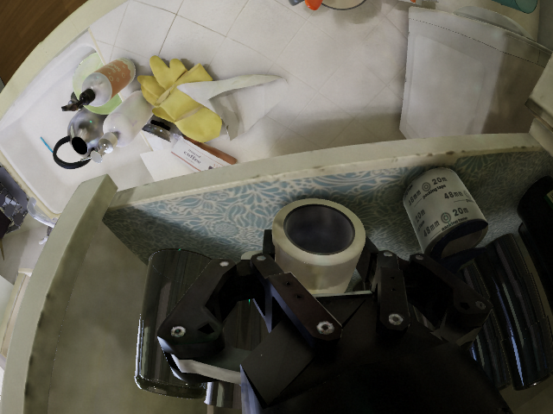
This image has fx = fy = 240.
The soap bottle at (100, 79) lies at roughly 29cm from the camera.
The depth of the paper towel at (236, 93) is 45cm.
The yellow rubber gloves at (169, 97) is at a depth of 41cm.
In camera coordinates, the point at (243, 357) has a depth of 7cm.
The depth of the white soap dispenser at (117, 120) is 35cm.
The camera is separated from the point at (268, 129) by 52cm.
The z-distance from the camera to the point at (118, 16) is 30cm.
